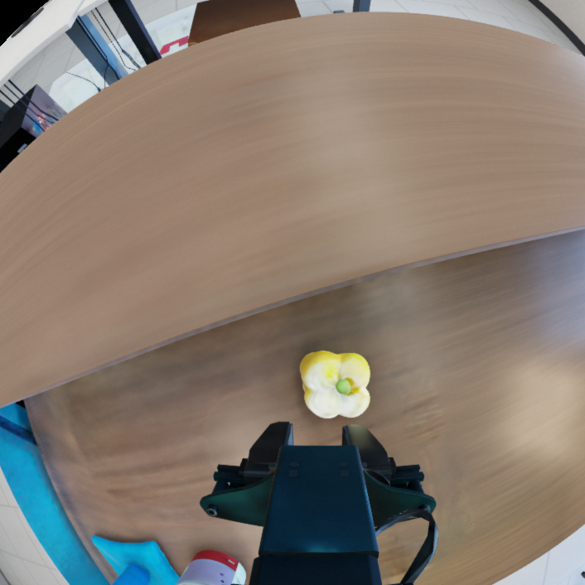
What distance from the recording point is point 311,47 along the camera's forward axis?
143 mm

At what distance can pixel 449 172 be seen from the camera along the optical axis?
123 mm

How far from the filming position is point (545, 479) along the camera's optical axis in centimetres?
19.4

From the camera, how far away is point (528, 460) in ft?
0.67

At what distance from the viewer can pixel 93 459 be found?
24.4cm

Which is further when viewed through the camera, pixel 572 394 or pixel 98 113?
pixel 572 394

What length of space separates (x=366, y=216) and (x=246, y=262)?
0.06 meters

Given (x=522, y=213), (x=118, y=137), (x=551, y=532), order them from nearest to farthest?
(x=522, y=213) → (x=118, y=137) → (x=551, y=532)

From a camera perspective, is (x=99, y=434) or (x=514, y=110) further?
(x=99, y=434)

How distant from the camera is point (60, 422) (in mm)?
254

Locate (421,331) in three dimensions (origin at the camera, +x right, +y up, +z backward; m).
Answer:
(0.111, -0.031, -0.236)

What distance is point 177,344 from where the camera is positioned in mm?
253

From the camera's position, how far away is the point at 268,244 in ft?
0.41

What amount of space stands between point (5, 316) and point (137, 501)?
0.23 metres

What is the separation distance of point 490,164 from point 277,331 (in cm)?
19.8

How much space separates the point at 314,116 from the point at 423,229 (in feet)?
0.26

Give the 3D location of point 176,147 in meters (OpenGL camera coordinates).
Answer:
(-0.062, 0.079, -0.138)
